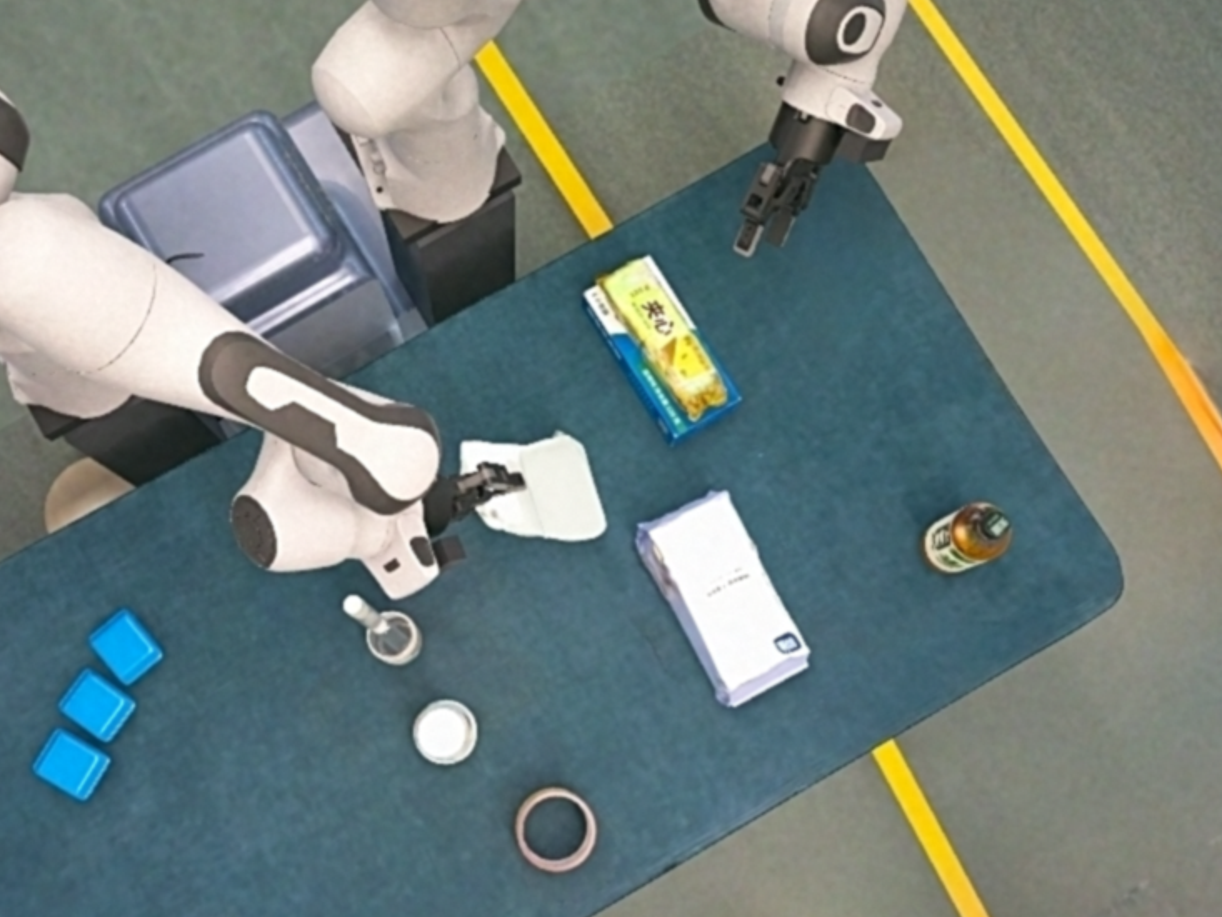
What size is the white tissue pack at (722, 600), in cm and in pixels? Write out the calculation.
Real size ≈ 23.5 cm
Opposite edges: (676, 510), (768, 688)
Size in pixels = √((768 − 676)² + (688 − 510)²) = 200 px
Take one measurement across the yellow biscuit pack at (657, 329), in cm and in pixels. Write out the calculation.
Real size ≈ 19.6 cm
Opposite edges: (618, 268), (708, 406)
Size in pixels = √((708 − 618)² + (406 − 268)²) = 165 px
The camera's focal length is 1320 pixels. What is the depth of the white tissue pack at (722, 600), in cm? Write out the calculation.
Depth = focal length × real size / size in pixels = 1320 × 23.5 / 200 = 155.1 cm
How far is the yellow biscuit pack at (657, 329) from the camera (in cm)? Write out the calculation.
Depth = focal length × real size / size in pixels = 1320 × 19.6 / 165 = 156.8 cm
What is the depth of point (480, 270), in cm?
188.0
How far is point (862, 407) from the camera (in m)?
1.65
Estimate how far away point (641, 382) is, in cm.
159.8
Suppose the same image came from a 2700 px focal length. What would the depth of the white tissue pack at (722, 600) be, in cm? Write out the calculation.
Depth = focal length × real size / size in pixels = 2700 × 23.5 / 200 = 317.2 cm
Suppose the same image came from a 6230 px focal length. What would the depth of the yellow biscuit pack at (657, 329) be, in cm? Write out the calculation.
Depth = focal length × real size / size in pixels = 6230 × 19.6 / 165 = 740.0 cm
